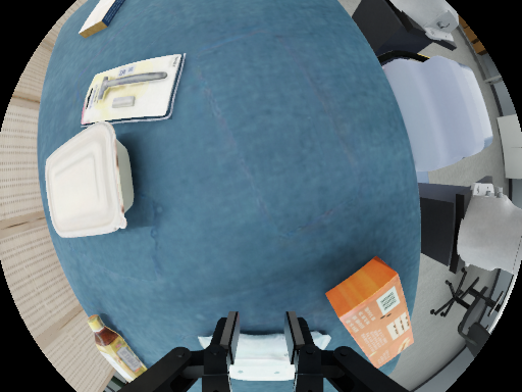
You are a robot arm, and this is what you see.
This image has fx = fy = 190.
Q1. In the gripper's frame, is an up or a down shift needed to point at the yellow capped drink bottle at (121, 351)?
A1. Shift down.

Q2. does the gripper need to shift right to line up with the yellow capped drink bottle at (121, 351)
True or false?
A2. False.

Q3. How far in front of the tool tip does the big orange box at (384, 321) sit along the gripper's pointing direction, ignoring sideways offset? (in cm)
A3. That'd be 5.4 centimeters.

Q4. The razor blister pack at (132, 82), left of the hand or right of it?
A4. Left.

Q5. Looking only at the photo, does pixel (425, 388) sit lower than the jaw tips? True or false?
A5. True.

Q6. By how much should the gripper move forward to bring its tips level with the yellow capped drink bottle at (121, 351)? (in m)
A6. 0.079 meters in the pointing direction.

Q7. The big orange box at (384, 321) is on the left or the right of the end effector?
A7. I'm going with right.

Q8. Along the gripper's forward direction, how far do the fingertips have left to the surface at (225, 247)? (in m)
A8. Roughly 0.101 meters.

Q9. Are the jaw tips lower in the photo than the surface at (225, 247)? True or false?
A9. True.

